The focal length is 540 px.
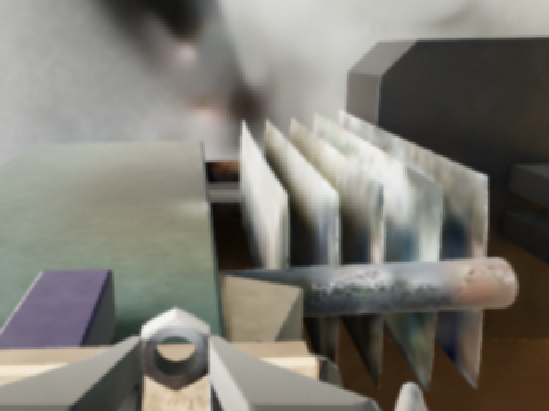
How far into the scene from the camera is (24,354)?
23.6 centimetres

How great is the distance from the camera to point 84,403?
77 mm

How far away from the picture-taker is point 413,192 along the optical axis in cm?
61.8

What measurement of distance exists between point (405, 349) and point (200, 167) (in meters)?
0.41

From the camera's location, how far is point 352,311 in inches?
21.65

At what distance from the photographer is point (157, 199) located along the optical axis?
0.68 meters

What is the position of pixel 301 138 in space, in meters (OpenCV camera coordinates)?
(0.044, -0.120, 0.985)

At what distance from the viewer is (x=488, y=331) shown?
120.1 cm

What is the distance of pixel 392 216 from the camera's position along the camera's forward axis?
68.2 cm

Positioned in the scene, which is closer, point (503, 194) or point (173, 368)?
point (173, 368)

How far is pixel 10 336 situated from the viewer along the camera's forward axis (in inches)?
10.53

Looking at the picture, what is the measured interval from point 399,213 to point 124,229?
1.048 ft

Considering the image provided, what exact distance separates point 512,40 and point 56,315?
3.235ft

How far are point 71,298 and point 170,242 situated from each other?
218mm

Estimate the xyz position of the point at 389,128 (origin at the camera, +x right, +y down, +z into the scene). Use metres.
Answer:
(0.208, -0.143, 1.048)

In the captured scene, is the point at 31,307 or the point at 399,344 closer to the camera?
the point at 31,307

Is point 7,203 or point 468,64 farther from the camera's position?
point 468,64
